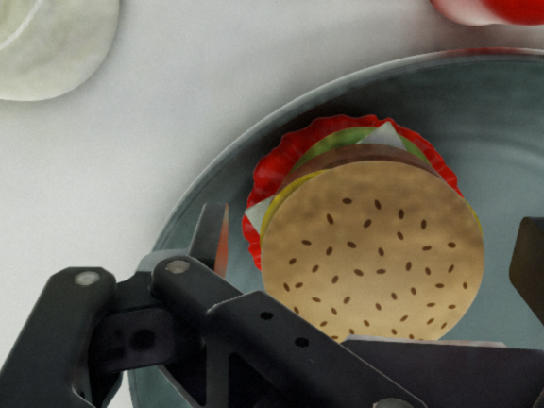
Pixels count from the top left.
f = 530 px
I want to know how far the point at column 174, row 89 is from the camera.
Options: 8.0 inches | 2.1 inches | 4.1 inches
8.0 inches
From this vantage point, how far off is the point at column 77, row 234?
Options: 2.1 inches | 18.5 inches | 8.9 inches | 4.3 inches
8.9 inches
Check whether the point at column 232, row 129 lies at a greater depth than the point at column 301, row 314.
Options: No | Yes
Yes
